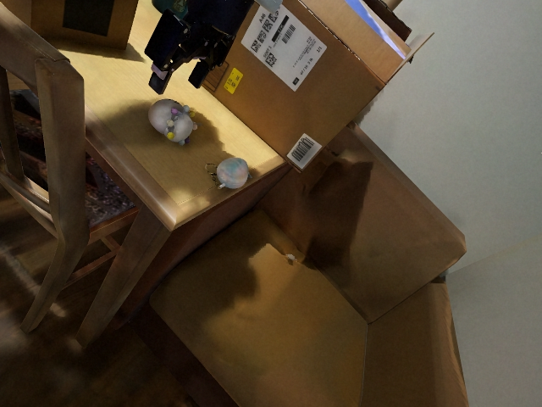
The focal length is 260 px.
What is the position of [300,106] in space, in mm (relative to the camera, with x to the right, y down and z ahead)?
(64, -214, 580)

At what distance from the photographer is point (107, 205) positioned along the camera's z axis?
2.096ft

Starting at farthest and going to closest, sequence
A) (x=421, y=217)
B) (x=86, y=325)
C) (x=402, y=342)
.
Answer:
(x=421, y=217), (x=402, y=342), (x=86, y=325)

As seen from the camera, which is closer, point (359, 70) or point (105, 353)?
point (359, 70)

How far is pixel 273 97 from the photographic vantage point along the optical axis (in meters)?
0.591

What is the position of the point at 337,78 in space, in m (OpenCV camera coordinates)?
(0.134, -0.252, 0.530)

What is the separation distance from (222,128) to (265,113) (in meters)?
0.112

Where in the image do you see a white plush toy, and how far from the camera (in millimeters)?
[168,119], 414 millimeters

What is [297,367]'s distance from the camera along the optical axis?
67.1 cm

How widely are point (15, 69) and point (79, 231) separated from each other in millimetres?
340

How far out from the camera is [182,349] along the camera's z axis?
768 millimetres

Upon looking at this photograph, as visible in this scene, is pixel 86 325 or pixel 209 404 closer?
pixel 86 325

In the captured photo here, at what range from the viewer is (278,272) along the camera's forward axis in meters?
0.839

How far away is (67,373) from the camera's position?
769 mm

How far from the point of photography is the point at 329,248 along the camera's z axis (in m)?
0.980

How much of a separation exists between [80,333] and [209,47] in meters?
0.870

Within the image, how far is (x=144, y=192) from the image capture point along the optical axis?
36.5cm

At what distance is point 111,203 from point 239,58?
45.8 cm
